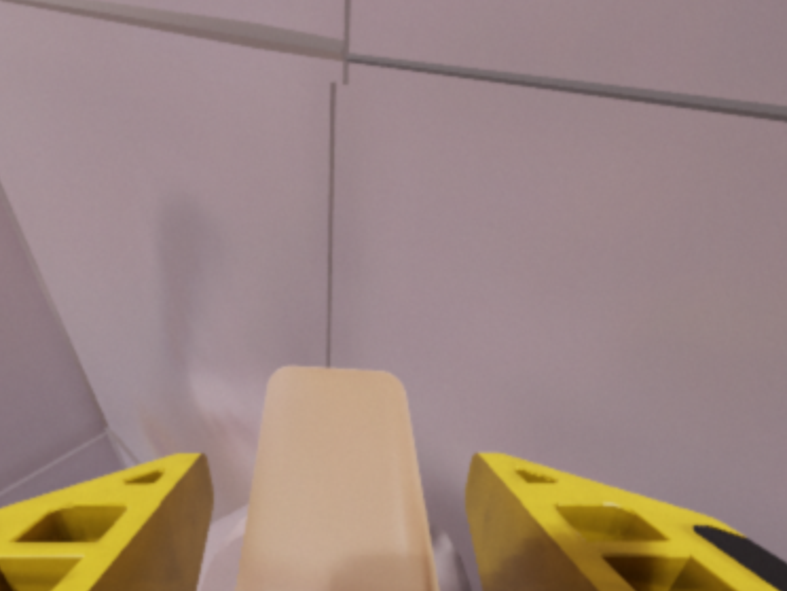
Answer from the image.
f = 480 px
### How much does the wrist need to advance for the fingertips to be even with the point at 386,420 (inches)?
0.2

